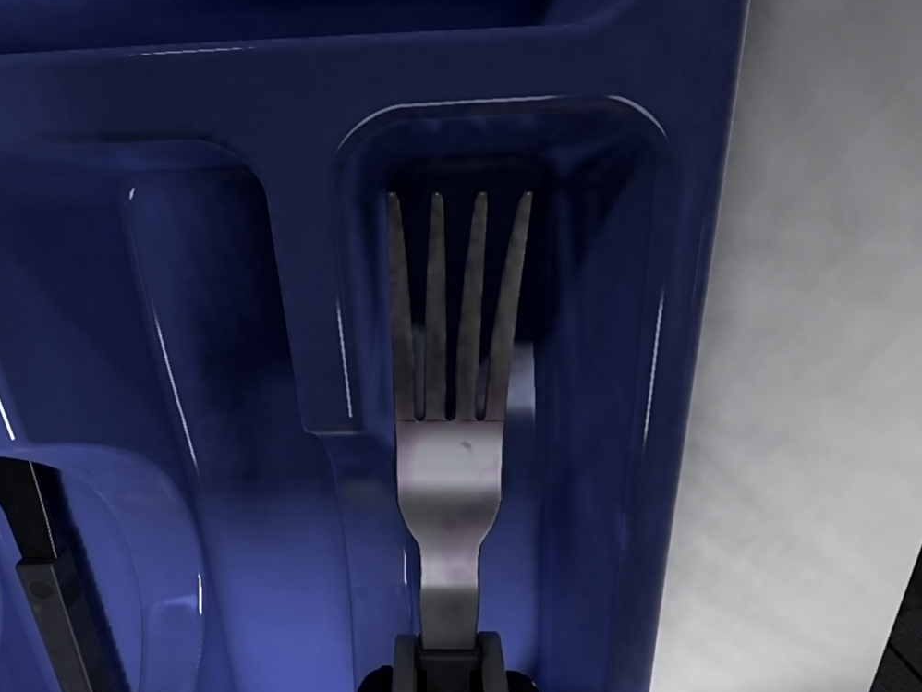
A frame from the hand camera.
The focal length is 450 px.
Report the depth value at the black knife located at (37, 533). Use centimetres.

13.7 cm

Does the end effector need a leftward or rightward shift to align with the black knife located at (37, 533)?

left

